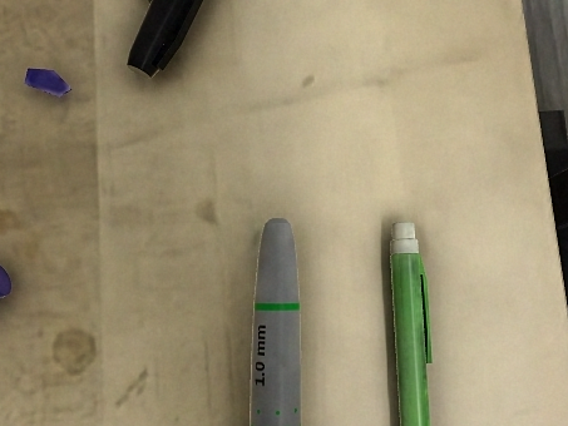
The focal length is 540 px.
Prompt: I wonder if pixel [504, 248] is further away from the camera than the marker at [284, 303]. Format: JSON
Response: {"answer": true}

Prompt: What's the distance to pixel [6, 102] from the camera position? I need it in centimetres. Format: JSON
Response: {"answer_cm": 17.2}

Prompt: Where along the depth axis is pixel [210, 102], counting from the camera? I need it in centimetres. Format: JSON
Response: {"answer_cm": 16.8}

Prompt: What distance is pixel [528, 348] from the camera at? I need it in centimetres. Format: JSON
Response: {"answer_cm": 15.1}

